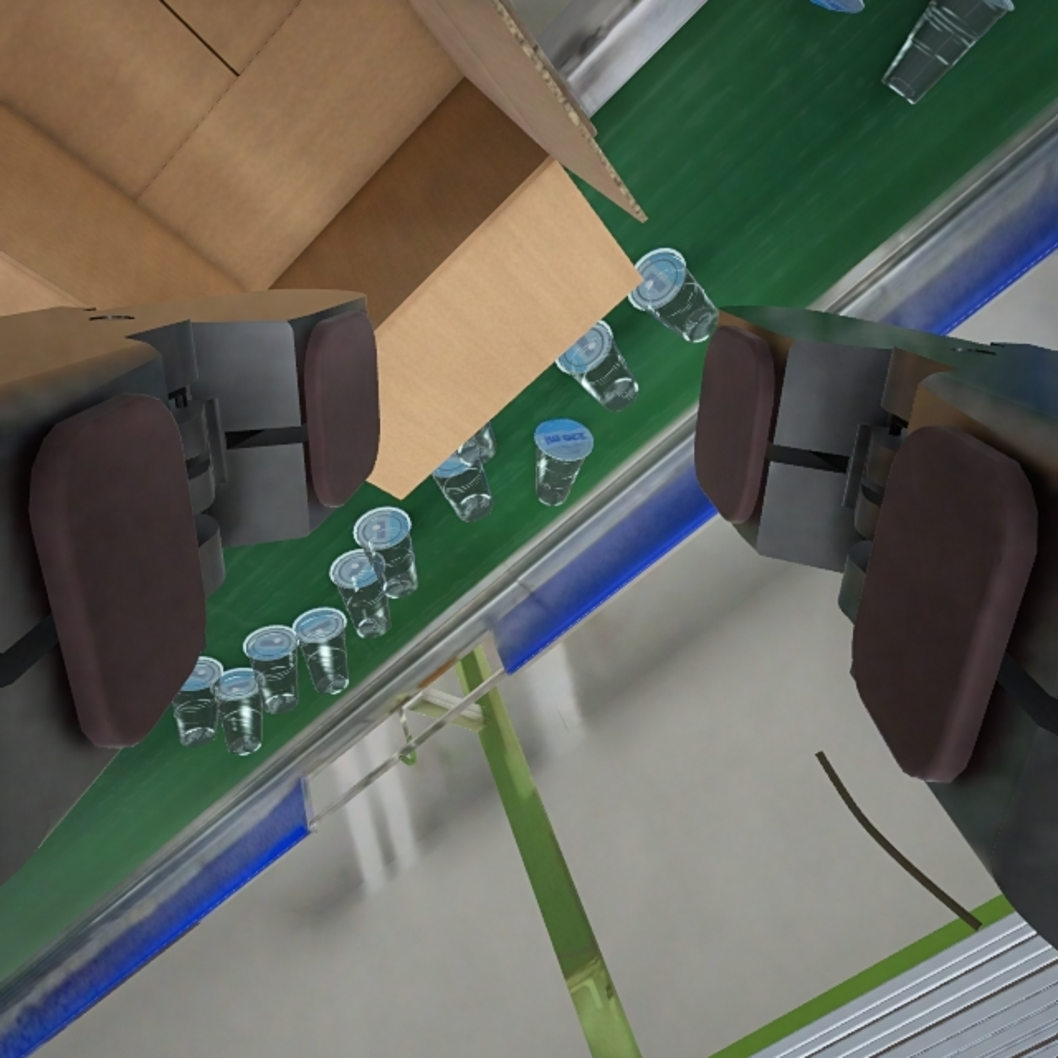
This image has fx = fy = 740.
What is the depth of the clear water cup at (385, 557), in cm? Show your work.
Physical span ≈ 9.9 cm
Opposite edges: (379, 507), (391, 596)
Apparent span = sqrt((391 - 379)^2 + (596 - 507)^2) = 90 px
Depth = focal length * physical span / apparent span = 740 * 9.9 / 90 = 81.4 cm
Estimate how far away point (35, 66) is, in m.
0.42
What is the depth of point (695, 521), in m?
0.82
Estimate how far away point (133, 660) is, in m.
0.07
